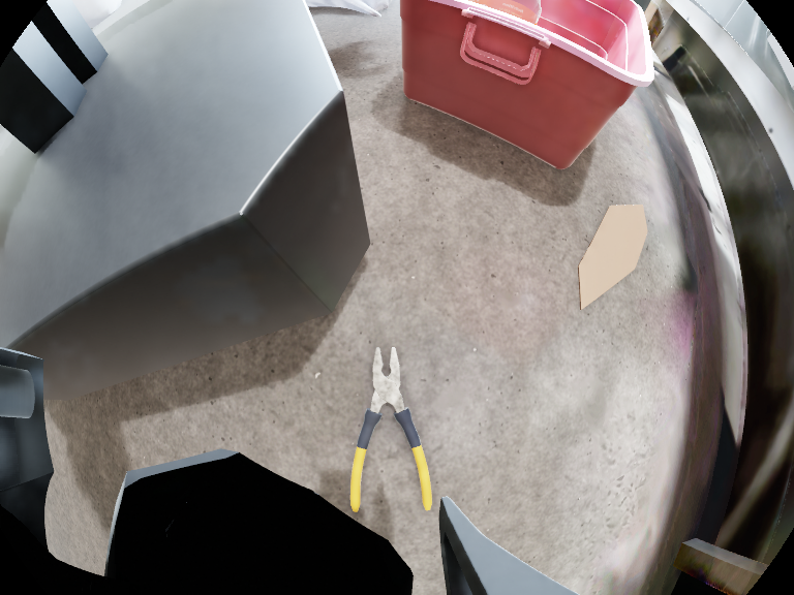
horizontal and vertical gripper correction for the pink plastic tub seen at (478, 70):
right 0.111 m, then up 0.334 m
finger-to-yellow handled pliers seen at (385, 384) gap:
0.219 m
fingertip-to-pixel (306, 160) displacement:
left 0.039 m, then up 0.147 m, then forward 0.067 m
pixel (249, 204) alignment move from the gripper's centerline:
left 0.058 m, then up 0.121 m
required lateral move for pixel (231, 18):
left
